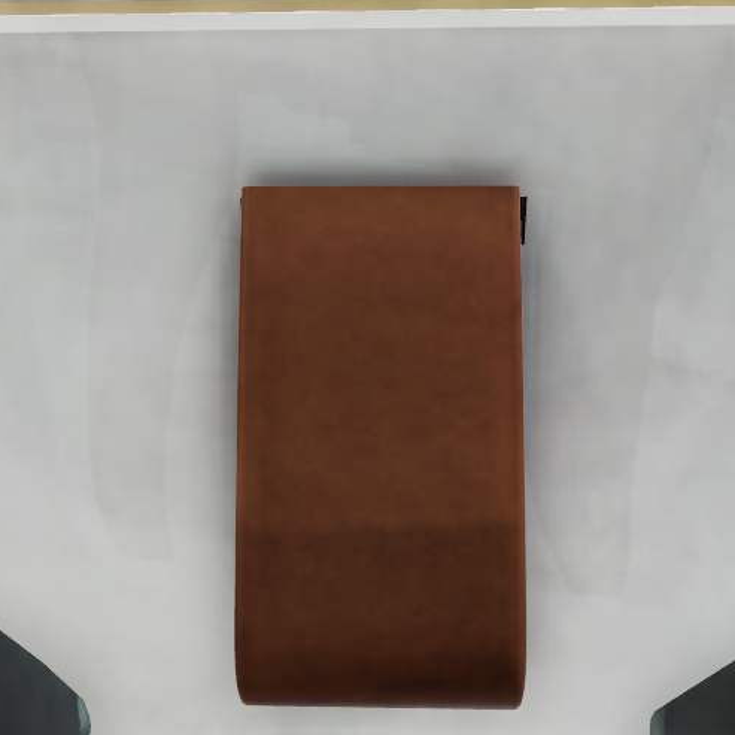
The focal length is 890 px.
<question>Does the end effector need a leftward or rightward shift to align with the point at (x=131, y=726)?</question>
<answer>Left</answer>
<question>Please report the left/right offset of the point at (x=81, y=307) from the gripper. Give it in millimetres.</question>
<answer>Left 23 mm</answer>
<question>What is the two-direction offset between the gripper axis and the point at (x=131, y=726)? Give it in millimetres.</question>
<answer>Left 23 mm; down 15 mm</answer>
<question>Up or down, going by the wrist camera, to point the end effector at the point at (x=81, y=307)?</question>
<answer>Up</answer>
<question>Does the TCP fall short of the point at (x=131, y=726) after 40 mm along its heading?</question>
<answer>No</answer>
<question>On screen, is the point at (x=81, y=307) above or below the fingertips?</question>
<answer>Above</answer>
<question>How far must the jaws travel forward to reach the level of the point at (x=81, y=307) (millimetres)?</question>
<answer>7 mm</answer>
